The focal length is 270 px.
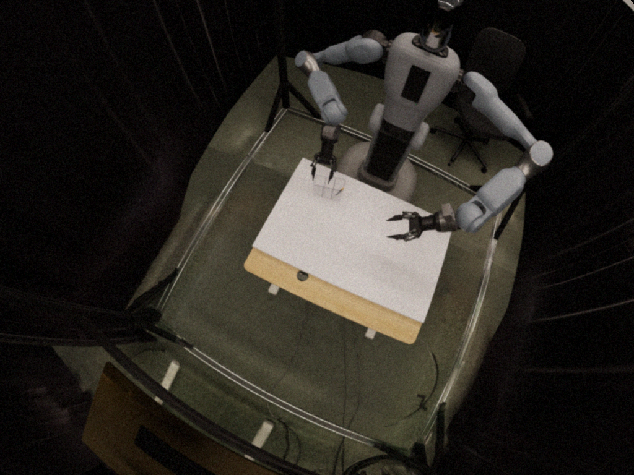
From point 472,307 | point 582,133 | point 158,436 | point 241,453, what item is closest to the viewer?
point 158,436

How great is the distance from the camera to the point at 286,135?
2.152 m

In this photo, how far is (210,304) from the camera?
1.702 metres

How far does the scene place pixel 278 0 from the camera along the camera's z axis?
1213 mm

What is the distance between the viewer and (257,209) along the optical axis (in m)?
1.929

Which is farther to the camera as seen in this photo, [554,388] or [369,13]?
[369,13]

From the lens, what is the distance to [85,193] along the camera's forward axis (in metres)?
1.031

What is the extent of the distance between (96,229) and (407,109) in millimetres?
1685

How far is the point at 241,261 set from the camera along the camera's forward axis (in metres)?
1.803

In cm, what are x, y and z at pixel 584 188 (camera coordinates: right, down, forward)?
(191.4, -34.8, 124.9)

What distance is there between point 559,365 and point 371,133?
7.183 ft

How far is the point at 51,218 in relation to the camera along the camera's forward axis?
2.764ft

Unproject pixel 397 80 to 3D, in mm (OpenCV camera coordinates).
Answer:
(291, -571, 841)

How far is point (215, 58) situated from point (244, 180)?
3.430ft

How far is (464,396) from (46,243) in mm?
2750

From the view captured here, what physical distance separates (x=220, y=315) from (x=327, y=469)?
1.307m

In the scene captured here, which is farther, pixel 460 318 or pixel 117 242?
pixel 460 318

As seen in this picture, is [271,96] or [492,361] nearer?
[492,361]

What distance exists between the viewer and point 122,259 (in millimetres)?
1469

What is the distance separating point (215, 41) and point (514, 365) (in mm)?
3157

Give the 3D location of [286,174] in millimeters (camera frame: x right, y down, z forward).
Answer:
(-234, -485, 2029)

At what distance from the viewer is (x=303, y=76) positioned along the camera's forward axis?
7.934 feet

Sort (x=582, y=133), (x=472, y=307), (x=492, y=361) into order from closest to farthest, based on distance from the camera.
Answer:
1. (x=582, y=133)
2. (x=492, y=361)
3. (x=472, y=307)
